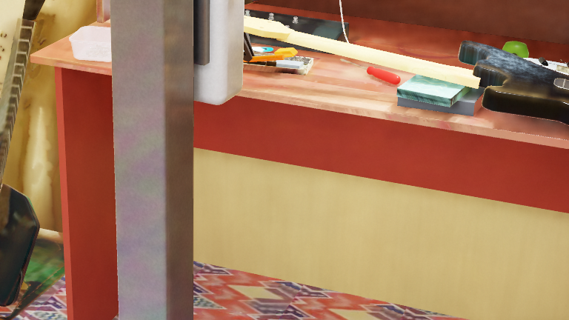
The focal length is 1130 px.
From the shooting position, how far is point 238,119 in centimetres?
303.4

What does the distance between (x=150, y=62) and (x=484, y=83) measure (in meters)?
0.78

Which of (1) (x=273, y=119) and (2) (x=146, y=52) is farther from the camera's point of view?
(1) (x=273, y=119)

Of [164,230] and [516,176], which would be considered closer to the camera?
[164,230]

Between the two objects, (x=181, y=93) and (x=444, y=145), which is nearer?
(x=181, y=93)

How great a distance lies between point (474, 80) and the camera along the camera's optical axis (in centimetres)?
228.2

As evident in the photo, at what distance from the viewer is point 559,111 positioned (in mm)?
2176

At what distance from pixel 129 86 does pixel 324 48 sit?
61.7cm

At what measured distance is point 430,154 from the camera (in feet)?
9.44

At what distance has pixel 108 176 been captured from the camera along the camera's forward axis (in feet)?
9.59

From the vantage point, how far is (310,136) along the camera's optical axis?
2976mm

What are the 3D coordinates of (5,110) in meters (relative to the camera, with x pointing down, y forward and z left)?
(-0.131, 3.020, 0.743)

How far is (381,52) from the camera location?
233.8 centimetres

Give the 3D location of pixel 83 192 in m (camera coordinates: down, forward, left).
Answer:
(0.082, 2.805, 0.498)

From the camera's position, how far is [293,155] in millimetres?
3015

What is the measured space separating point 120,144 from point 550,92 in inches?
33.75

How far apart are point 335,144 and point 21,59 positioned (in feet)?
2.82
